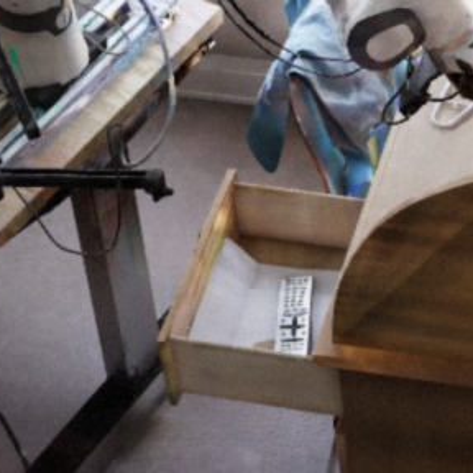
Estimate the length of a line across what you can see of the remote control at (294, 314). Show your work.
Physical size ≈ 5.3 cm
Opposite edges: (277, 314), (312, 316)
Apparent size = √((312 − 277)² + (316 − 314)²) = 35 px
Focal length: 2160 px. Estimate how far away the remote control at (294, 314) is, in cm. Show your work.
Depth = focal length × physical size ÷ apparent size = 2160 × 5.3 ÷ 35 = 327.1 cm
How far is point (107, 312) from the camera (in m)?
3.732
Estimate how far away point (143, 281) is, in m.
3.769
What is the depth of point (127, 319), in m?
3.761
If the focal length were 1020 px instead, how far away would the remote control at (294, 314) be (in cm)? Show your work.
Depth = focal length × physical size ÷ apparent size = 1020 × 5.3 ÷ 35 = 154.5 cm
